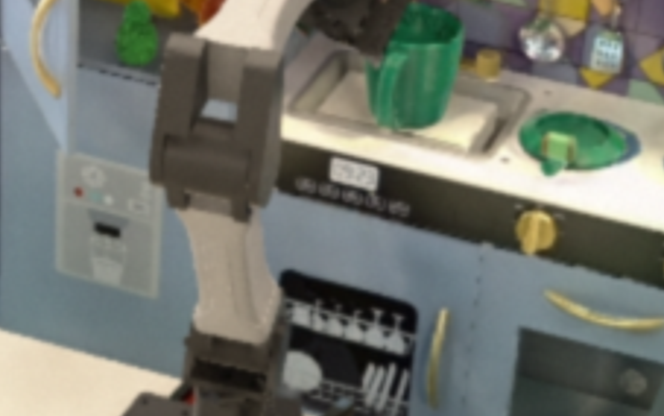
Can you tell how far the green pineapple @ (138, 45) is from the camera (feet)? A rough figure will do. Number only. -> 7
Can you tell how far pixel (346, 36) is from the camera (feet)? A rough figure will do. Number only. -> 7
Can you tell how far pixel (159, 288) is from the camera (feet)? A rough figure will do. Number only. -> 8
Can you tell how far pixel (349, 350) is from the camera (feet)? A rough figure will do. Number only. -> 8
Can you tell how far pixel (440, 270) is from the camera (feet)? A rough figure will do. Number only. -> 7
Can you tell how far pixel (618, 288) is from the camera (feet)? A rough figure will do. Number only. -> 7
